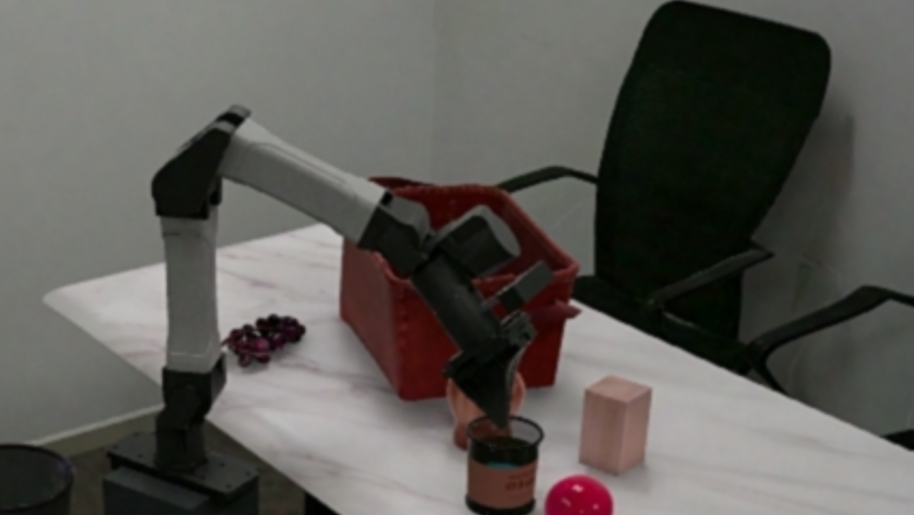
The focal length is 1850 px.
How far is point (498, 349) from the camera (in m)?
2.064
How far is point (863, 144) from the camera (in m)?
3.134
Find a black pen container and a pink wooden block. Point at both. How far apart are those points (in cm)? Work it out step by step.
Black pen container: pixel (490, 479), depth ≈ 217.9 cm
Pink wooden block: pixel (626, 409), depth ≈ 225.0 cm
Gap across the image ≈ 19.7 cm
Depth gap = 225.0 - 217.9 = 7.1 cm
Straight-line distance = √(gap across the image² + depth gap²) = √(19.7² + 7.1²) = 20.9 cm
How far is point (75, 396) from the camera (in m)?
3.885
